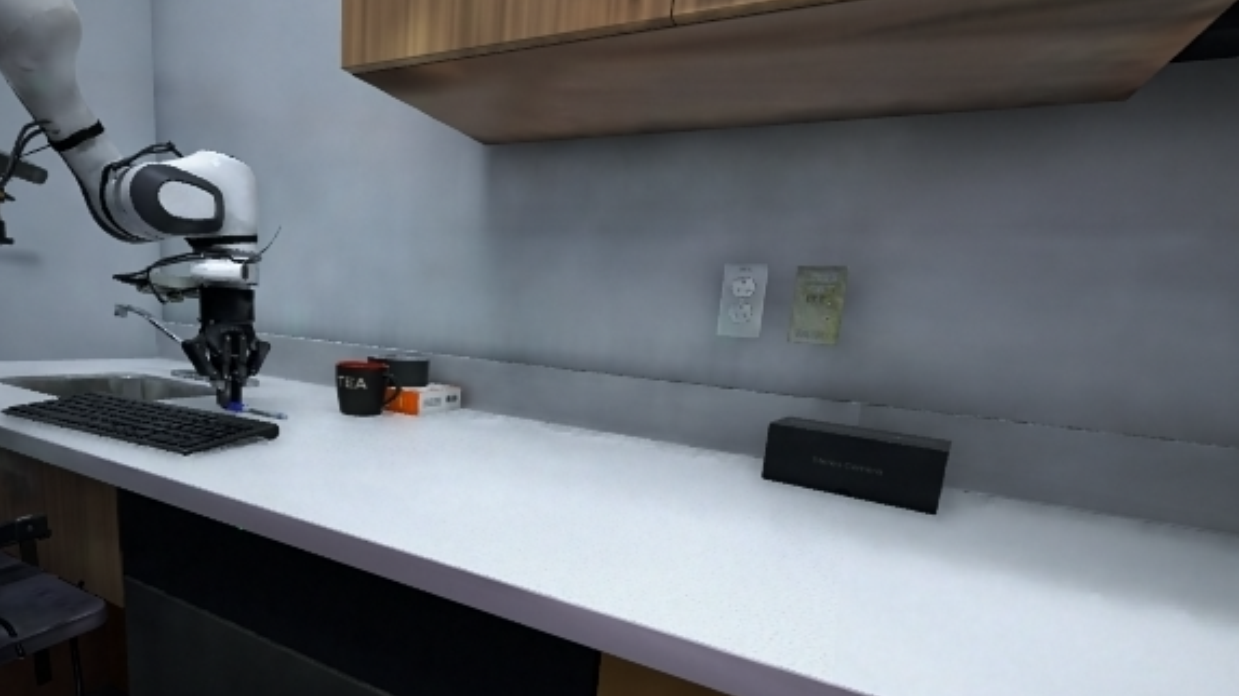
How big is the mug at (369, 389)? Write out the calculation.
Actual size ≈ 10.6 cm
Edge pixels: (337, 389), (402, 389)
Apparent size = 402 - 337 = 65 px
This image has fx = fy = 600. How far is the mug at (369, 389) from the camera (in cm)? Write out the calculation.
Distance from the camera = focal length · actual size / apparent size = 600 · 10.6 / 65 = 97.8 cm
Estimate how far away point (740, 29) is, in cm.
61.1
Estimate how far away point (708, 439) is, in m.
0.970
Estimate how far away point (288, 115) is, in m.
1.324
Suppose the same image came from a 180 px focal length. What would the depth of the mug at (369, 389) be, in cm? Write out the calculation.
Distance from the camera = focal length · actual size / apparent size = 180 · 10.6 / 65 = 29.4 cm
